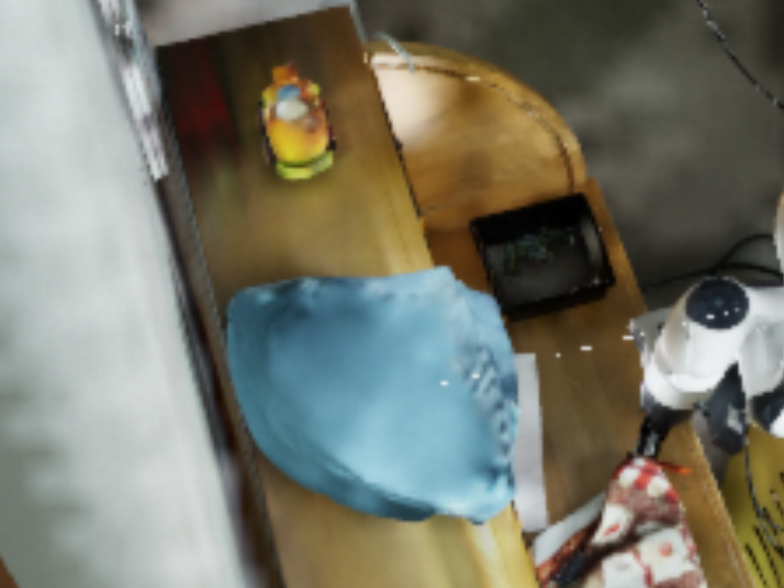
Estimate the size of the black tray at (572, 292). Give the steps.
Actual size ≈ 16.7 cm
Opposite edges: (486, 273), (601, 240)
Size in the image = √((601 − 486)² + (273 − 240)²) = 120 px
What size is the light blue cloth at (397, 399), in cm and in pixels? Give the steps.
Actual size ≈ 29.6 cm
Opposite edges: (241, 411), (517, 391)
Size in the image = √((517 − 241)² + (411 − 391)²) = 277 px
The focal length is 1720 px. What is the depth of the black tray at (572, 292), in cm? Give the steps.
Depth = focal length × actual size / size in the image = 1720 × 16.7 / 120 = 239.4 cm
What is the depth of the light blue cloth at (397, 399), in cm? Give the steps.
Depth = focal length × actual size / size in the image = 1720 × 29.6 / 277 = 183.8 cm
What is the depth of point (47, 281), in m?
0.750
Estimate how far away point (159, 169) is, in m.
1.868
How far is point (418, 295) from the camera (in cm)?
180.4
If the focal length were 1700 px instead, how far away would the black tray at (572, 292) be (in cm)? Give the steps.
Depth = focal length × actual size / size in the image = 1700 × 16.7 / 120 = 236.6 cm
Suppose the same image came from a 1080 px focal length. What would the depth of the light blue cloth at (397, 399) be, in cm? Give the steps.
Depth = focal length × actual size / size in the image = 1080 × 29.6 / 277 = 115.4 cm
